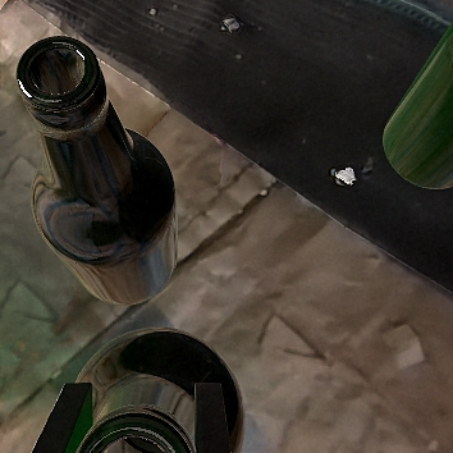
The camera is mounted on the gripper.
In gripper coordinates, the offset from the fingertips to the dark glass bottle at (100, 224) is 28 mm left, 31 mm up and 112 mm forward.
